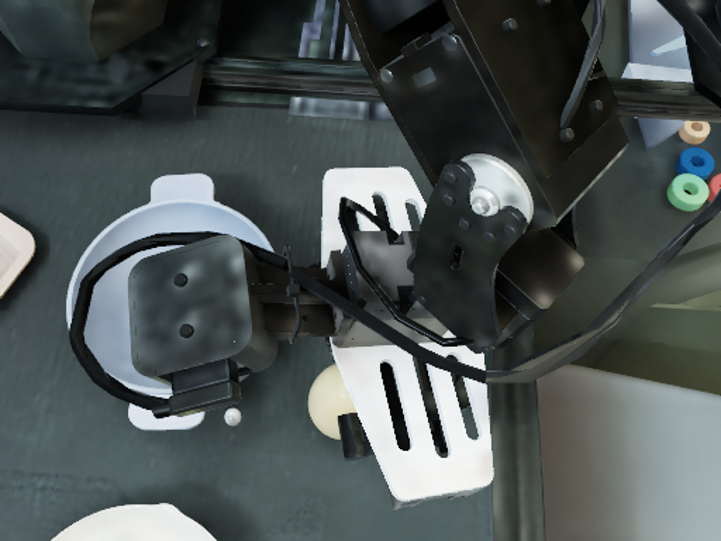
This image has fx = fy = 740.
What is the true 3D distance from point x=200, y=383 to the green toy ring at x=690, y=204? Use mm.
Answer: About 635 mm
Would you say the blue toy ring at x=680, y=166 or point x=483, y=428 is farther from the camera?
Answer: The blue toy ring at x=680, y=166
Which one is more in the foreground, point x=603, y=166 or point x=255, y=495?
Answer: Point x=603, y=166
